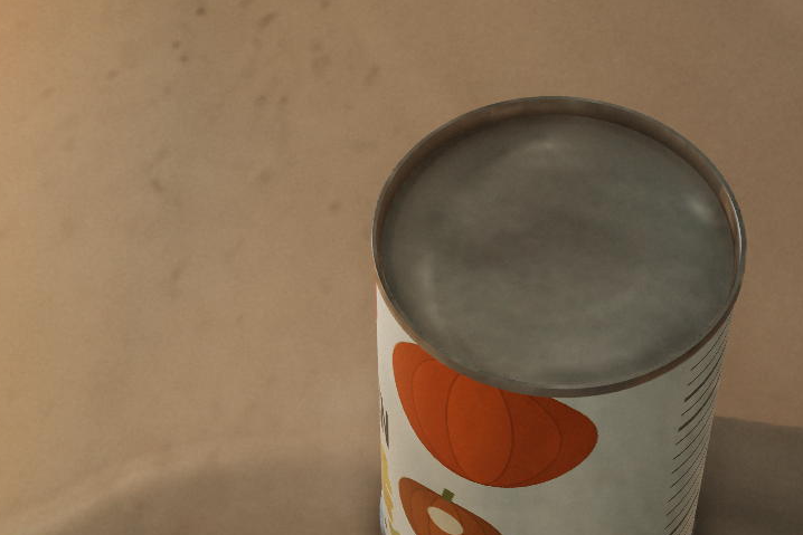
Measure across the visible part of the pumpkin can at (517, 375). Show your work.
Physical size ≈ 7.1 cm
Edge pixels: (378, 375), (721, 375)
Size in the image = 721 - 378 = 343 px
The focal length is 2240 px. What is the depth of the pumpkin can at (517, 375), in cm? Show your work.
Distance from the camera = focal length * physical size / size in the image = 2240 * 7.1 / 343 = 46.4 cm
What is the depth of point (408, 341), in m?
0.45
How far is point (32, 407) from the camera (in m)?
0.57
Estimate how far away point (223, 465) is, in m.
0.56
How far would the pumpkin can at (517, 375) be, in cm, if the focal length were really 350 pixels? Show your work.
Distance from the camera = focal length * physical size / size in the image = 350 * 7.1 / 343 = 7.2 cm
